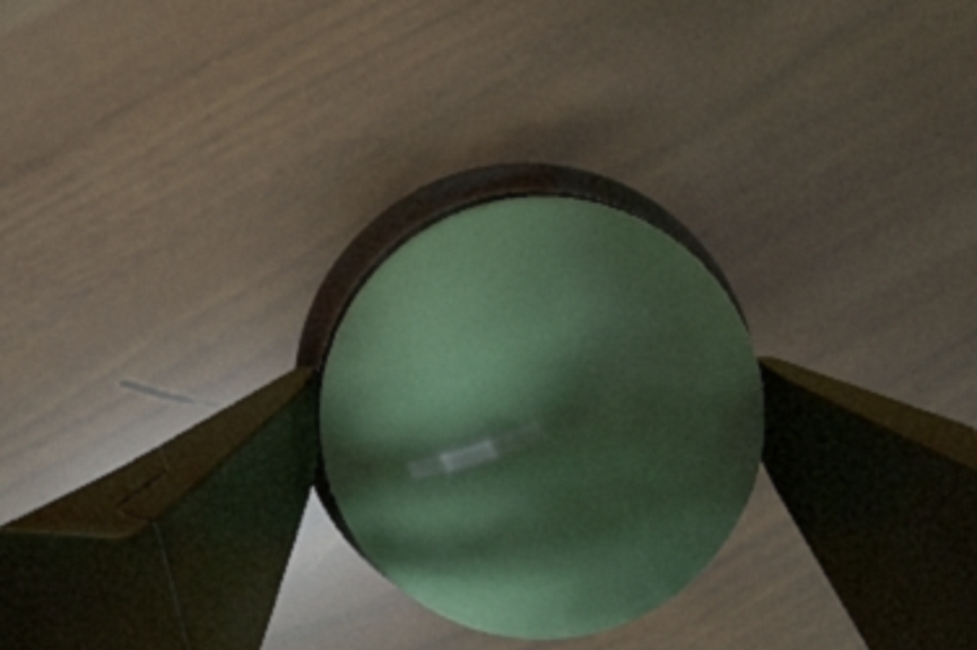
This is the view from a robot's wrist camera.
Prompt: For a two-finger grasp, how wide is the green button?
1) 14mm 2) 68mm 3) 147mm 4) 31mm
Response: 2) 68mm

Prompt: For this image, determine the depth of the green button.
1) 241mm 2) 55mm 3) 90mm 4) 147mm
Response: 3) 90mm

